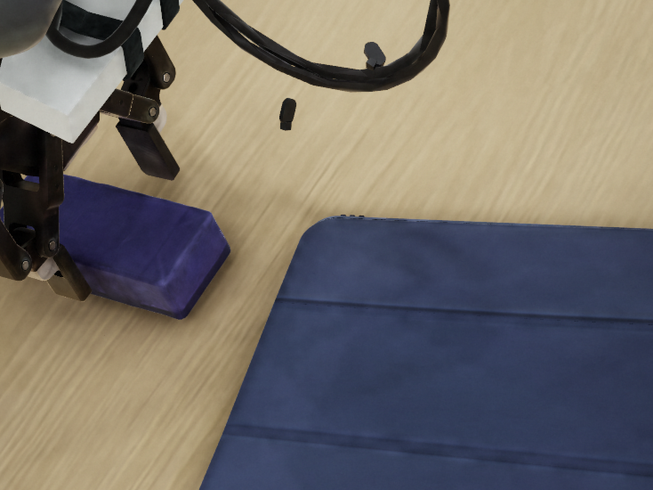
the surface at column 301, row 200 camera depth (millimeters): 946
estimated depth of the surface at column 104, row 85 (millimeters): 761
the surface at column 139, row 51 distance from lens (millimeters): 772
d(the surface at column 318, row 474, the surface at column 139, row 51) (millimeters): 200
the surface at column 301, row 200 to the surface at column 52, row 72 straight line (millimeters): 222
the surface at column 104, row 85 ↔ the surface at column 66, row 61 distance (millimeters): 18
